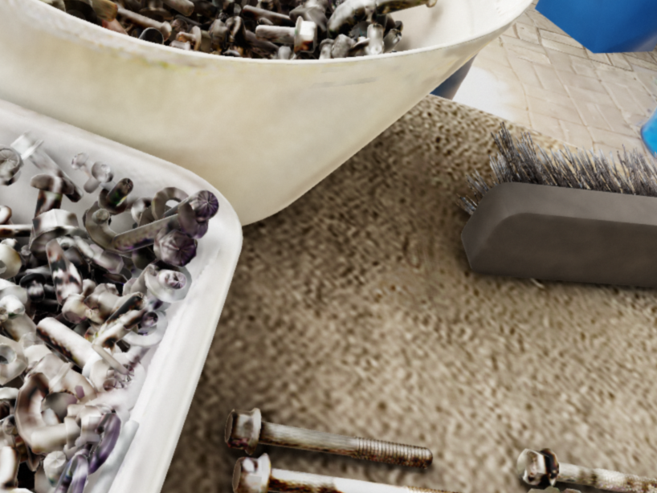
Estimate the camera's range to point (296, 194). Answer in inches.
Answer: 8.5 inches
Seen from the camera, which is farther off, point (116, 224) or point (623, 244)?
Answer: Point (623, 244)
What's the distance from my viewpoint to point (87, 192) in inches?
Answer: 6.2 inches
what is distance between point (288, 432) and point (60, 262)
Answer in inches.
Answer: 2.6 inches
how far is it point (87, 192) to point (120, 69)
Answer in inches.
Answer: 1.2 inches
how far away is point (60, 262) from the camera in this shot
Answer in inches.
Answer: 5.8 inches
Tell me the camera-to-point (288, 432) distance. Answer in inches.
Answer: 6.6 inches
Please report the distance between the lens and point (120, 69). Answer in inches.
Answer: 5.7 inches
